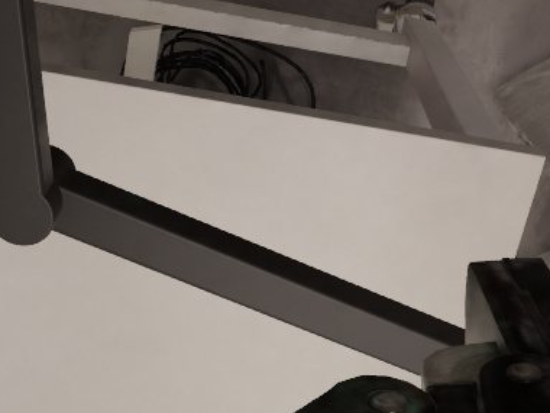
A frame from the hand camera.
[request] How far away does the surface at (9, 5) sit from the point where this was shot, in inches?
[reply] 14.6 inches
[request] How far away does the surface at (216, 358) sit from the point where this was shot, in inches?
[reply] 38.0 inches
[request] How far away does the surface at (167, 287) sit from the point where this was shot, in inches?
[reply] 36.8 inches
